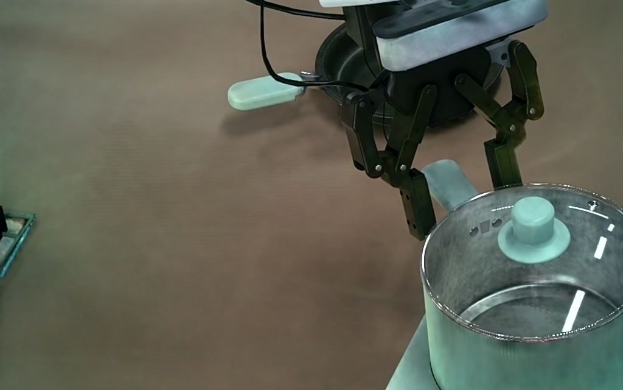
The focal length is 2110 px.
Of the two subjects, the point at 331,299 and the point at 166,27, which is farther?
the point at 166,27

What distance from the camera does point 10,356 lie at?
1.632 metres

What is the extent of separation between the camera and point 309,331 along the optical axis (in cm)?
162.0

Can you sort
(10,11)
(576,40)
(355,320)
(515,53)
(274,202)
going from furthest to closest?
(10,11), (576,40), (274,202), (355,320), (515,53)

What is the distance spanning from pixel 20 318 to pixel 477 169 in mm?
394

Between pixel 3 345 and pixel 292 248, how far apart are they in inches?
9.54

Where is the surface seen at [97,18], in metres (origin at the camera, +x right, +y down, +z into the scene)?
(-0.200, -0.165, 1.969)

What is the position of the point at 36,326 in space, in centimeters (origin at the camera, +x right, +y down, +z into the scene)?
(-21.6, 10.3, 165.6)

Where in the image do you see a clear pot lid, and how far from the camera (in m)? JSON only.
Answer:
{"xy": [487, 241], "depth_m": 1.444}

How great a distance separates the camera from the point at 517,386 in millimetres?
1421

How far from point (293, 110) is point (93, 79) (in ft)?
0.638

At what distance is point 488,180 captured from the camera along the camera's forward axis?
1.735 metres

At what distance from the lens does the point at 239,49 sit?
190.9 centimetres

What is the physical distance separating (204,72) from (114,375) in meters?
0.379

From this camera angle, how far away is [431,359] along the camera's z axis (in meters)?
1.491

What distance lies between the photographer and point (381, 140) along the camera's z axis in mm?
1788

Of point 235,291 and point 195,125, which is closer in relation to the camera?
point 235,291

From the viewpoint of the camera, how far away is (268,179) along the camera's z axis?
5.788ft
